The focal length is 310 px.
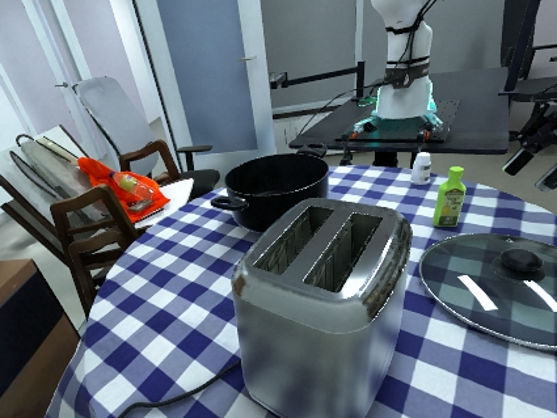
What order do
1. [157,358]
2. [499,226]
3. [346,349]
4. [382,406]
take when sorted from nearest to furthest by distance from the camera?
1. [346,349]
2. [382,406]
3. [157,358]
4. [499,226]

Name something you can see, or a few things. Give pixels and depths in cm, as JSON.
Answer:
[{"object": "silver toaster", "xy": [325, 349], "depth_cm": 26.6}, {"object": "office chair", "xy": [121, 118], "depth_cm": 175.7}, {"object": "green bottle", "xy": [451, 198], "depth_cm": 63.6}]

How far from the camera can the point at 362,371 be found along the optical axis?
11.16 inches

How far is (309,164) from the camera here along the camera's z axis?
823mm

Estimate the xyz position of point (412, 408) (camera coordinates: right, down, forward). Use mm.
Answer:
(148, 229, 358)

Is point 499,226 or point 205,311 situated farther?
point 499,226

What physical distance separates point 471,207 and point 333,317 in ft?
1.937

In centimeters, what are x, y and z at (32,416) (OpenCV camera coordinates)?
(-58.7, 49.2, 61.9)

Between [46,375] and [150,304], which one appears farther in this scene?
[46,375]

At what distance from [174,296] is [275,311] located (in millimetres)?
335

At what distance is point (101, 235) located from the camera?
3.337ft

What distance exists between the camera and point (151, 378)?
40.1 centimetres

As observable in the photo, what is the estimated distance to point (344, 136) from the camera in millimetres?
995

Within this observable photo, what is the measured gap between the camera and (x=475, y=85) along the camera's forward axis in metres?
1.502

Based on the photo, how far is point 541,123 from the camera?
0.538 meters

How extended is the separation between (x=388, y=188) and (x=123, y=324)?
2.264 feet

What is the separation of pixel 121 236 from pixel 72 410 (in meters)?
0.695

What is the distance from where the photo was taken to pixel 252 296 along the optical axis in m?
0.293
